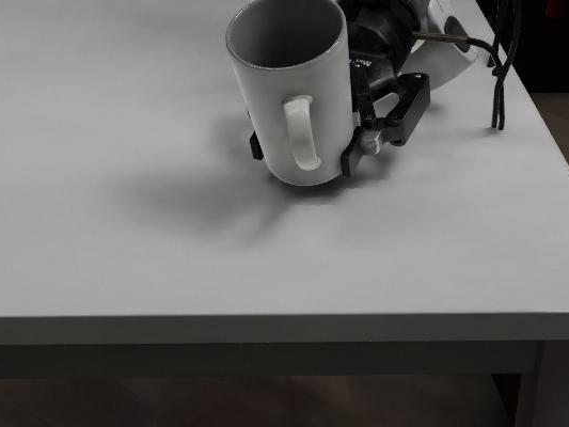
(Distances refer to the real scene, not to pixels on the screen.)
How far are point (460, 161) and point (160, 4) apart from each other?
469 millimetres

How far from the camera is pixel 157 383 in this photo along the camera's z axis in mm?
1834

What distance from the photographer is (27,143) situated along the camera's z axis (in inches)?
37.03

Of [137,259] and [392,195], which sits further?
[392,195]

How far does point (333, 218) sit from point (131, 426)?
99.8 cm

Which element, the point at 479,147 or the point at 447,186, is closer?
the point at 447,186

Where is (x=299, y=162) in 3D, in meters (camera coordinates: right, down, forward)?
(0.010, -0.035, 0.780)

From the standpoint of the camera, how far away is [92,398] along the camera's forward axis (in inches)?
70.79

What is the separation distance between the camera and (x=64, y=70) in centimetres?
107.9

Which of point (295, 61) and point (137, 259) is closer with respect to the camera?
point (137, 259)

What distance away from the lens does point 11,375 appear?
0.760 meters

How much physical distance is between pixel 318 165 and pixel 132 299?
7.10 inches

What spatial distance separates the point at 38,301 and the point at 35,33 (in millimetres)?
502

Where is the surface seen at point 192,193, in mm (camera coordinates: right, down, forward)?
(-70, -15, 868)

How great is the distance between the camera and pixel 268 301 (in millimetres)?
740

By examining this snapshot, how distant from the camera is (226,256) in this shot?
788mm

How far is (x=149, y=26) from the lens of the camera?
118.9 centimetres
